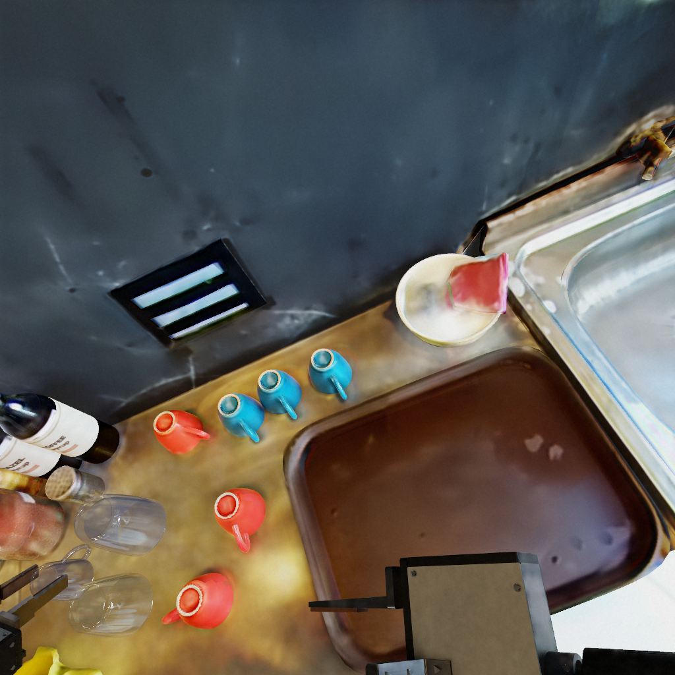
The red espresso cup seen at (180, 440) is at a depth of 26.1 inches.
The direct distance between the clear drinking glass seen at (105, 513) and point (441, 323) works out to 20.4 inches.
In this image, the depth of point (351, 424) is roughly 25.4 inches.
